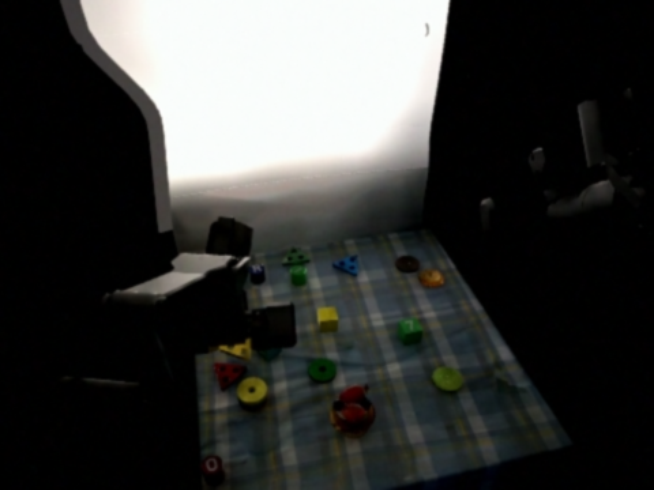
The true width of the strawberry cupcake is 67 millimeters.
